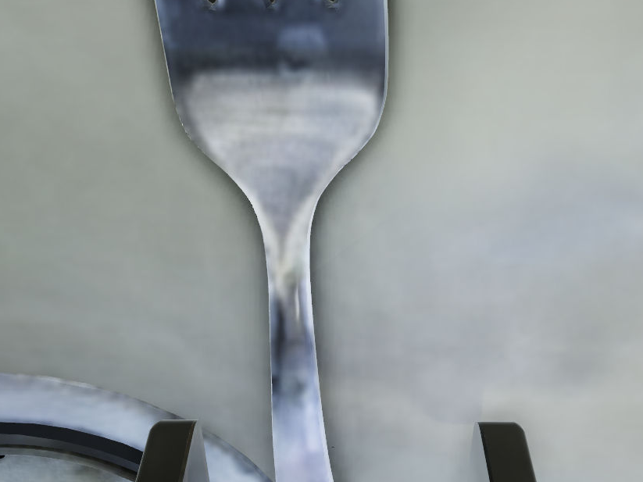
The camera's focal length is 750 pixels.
In camera coordinates, the silver fork located at (x=257, y=98) has a depth of 3.8 inches.
When the spot at (x=77, y=421) and the spot at (x=314, y=140) are compared by distance to the camera, the closer is the spot at (x=314, y=140).
The spot at (x=28, y=396) and the silver fork located at (x=257, y=98) sit about 2.9 inches from each other.
Compared with the spot at (x=269, y=34), the spot at (x=28, y=396) is farther from the lens by 1.8 inches.
